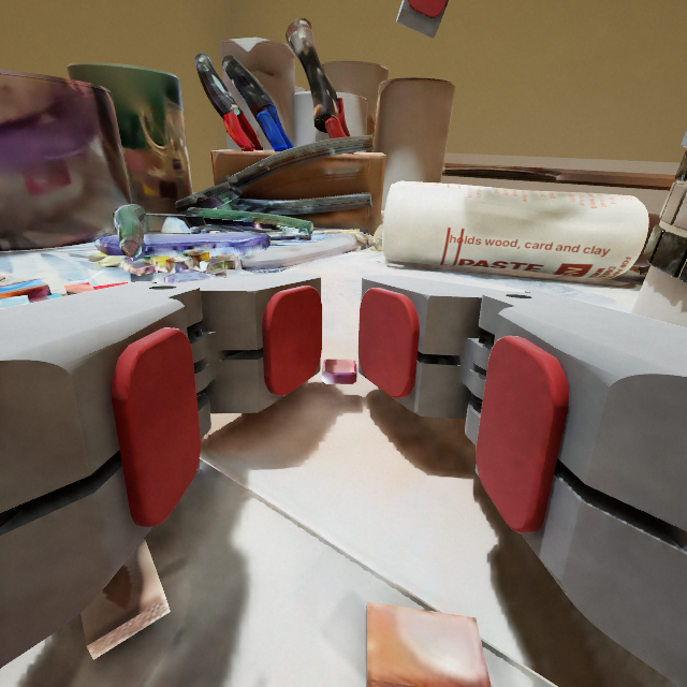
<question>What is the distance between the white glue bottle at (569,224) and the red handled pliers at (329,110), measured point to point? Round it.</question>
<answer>Roughly 10 inches</answer>
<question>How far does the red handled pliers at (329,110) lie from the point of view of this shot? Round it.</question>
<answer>Roughly 15 inches</answer>
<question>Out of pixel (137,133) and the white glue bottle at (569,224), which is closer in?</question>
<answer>The white glue bottle at (569,224)</answer>
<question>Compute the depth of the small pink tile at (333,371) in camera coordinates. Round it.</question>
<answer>Roughly 5 inches</answer>
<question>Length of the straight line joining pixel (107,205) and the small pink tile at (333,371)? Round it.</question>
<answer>Roughly 14 inches</answer>
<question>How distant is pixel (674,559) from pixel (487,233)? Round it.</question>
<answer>Roughly 11 inches</answer>
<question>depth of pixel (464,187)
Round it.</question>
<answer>Roughly 11 inches</answer>
